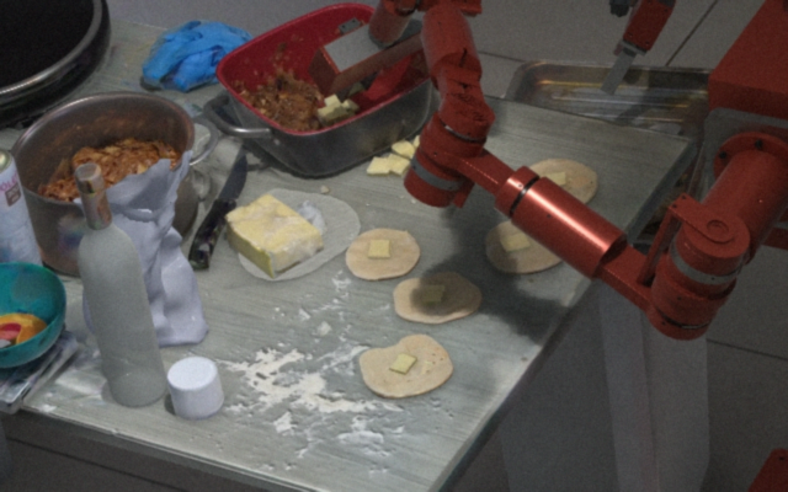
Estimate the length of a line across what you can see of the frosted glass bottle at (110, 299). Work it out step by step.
Actual size ≈ 6.8 cm
Endpoints: (88, 305), (146, 290)
Apparent size = √((146 − 88)² + (305 − 290)²) = 60 px
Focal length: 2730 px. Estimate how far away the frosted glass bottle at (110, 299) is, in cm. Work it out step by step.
Distance from the camera = focal length × actual size ÷ apparent size = 2730 × 6.8 ÷ 60 = 309.4 cm
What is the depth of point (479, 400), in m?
3.143
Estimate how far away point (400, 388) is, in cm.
316.8
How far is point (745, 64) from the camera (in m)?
3.094
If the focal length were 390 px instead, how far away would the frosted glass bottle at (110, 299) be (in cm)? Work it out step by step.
Distance from the camera = focal length × actual size ÷ apparent size = 390 × 6.8 ÷ 60 = 44.2 cm
